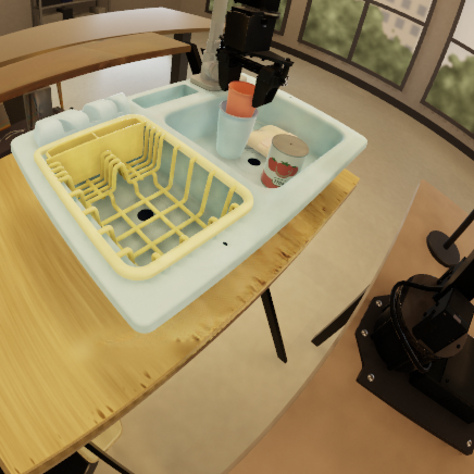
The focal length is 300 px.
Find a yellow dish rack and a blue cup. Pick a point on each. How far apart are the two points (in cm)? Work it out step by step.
Yellow dish rack: pixel (103, 151), depth ≈ 29.6 cm
Blue cup: pixel (233, 145), depth ≈ 37.2 cm
Offset across the image ≈ 14.1 cm
Depth offset = 37.2 - 29.6 = 7.6 cm
Distance = √(offset across the image² + depth offset²) = √(14.1² + 7.6²) = 16.0 cm
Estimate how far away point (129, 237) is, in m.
0.279
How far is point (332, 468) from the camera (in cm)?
18.5
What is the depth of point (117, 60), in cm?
49.4
